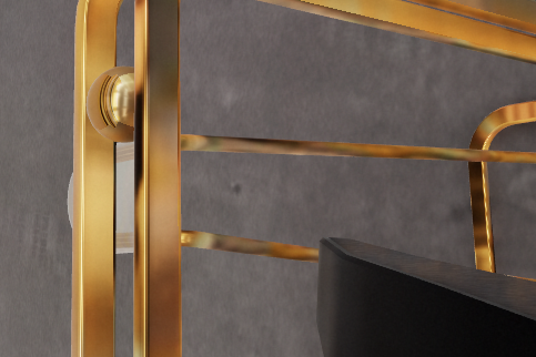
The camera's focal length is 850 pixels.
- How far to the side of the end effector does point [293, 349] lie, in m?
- Roughly 0.052 m to the right.
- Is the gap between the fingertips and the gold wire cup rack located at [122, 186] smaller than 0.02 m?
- no
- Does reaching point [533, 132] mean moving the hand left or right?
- Point [533, 132]? right.
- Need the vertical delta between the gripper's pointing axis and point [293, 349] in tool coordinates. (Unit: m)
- Just 0.098 m down.
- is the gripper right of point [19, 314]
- yes
